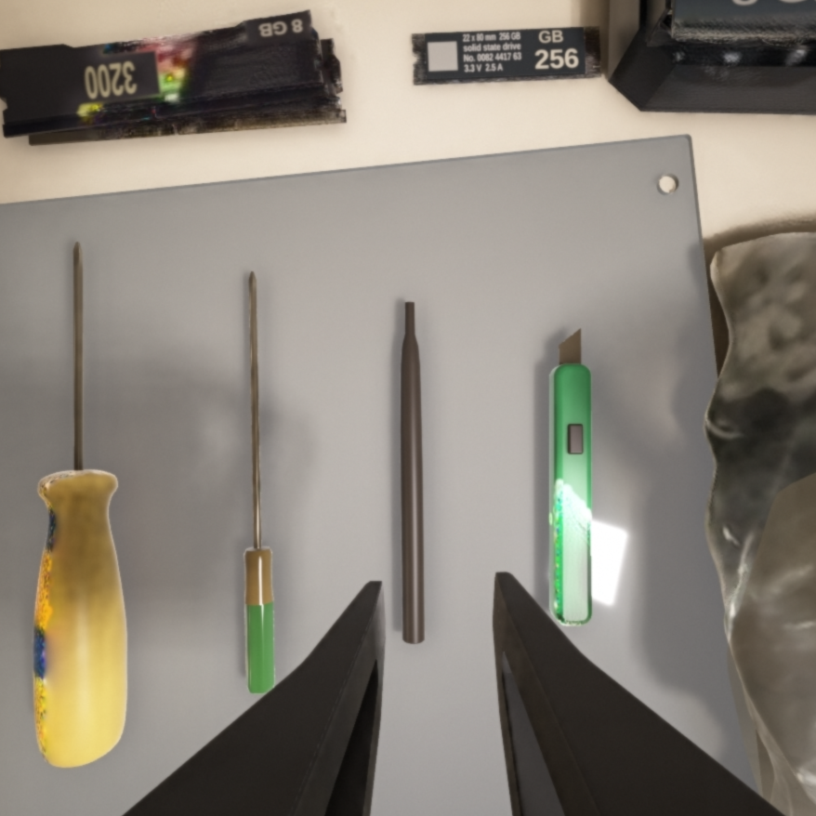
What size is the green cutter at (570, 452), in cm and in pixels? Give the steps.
Physical span ≈ 11.5 cm
Edges: (570, 335), (570, 625)
Span in the image = 625 − 335 = 290 px
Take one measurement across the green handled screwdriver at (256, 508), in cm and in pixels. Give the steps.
Physical span ≈ 16.9 cm
Edges: (252, 271), (260, 694)
Span in the image = √((260 − 252)² + (694 − 271)²) = 423 px
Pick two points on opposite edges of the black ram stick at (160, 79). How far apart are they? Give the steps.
Physical span ≈ 3.1 cm
Edges: (155, 37), (166, 116)
Span in the image = √((166 − 155)² + (116 − 37)²) = 80 px
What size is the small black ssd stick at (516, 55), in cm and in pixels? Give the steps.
Physical span ≈ 7.8 cm
Edges: (416, 59), (600, 52)
Span in the image = √((600 − 416)² + (59 − 52)²) = 184 px
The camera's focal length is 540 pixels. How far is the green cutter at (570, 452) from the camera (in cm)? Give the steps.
Distance = focal length × physical span ÷ span in the image = 540 × 11.5 ÷ 290 = 21.4 cm
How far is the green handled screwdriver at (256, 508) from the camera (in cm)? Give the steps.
Distance = focal length × physical span ÷ span in the image = 540 × 16.9 ÷ 423 = 21.6 cm
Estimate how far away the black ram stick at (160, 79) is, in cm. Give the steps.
Distance = focal length × physical span ÷ span in the image = 540 × 3.1 ÷ 80 = 20.9 cm
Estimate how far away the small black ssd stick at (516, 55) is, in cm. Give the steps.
Distance = focal length × physical span ÷ span in the image = 540 × 7.8 ÷ 184 = 22.9 cm
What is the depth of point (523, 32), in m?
0.228
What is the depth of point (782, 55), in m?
0.198
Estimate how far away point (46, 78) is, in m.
0.218
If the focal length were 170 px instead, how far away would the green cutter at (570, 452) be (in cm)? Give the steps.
Distance = focal length × physical span ÷ span in the image = 170 × 11.5 ÷ 290 = 6.7 cm
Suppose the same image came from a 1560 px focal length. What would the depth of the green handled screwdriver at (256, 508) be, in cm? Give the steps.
Distance = focal length × physical span ÷ span in the image = 1560 × 16.9 ÷ 423 = 62.3 cm
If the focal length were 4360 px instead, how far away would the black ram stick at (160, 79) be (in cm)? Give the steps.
Distance = focal length × physical span ÷ span in the image = 4360 × 3.1 ÷ 80 = 168.9 cm
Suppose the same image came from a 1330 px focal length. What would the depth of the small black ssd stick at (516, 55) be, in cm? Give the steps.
Distance = focal length × physical span ÷ span in the image = 1330 × 7.8 ÷ 184 = 56.4 cm
